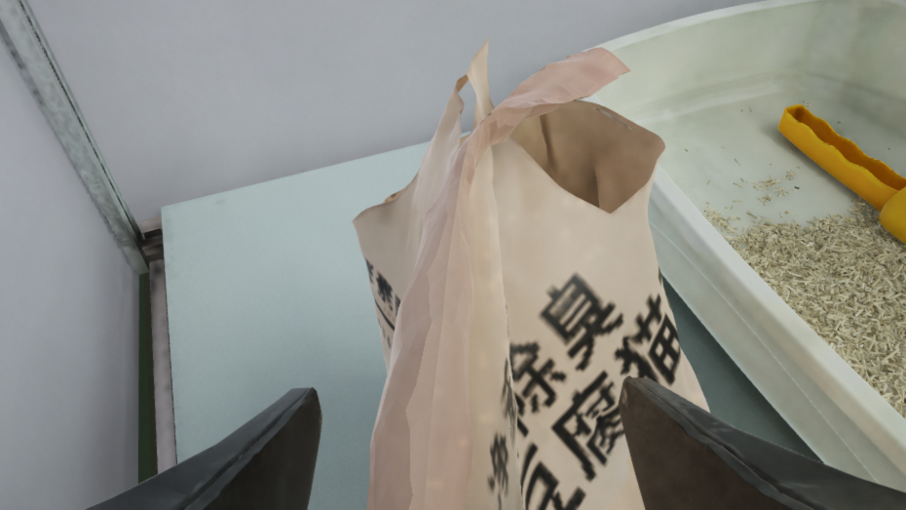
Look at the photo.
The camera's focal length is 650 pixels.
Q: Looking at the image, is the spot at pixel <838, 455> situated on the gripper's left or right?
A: Right
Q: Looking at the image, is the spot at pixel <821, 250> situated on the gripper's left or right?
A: Right
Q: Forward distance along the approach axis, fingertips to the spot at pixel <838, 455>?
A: 8.0 cm
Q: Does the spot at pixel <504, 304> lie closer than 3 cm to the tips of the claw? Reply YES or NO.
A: YES
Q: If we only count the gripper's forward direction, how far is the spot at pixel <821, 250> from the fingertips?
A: 24.1 cm
